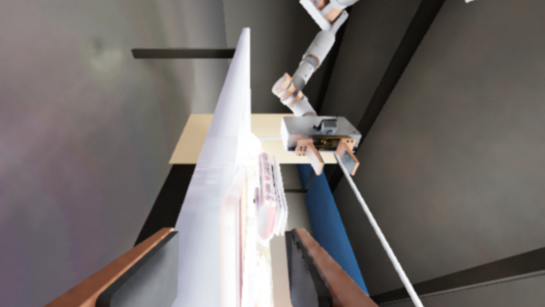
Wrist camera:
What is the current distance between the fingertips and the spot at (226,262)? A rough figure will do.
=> 3 centimetres
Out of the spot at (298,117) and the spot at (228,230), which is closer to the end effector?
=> the spot at (228,230)
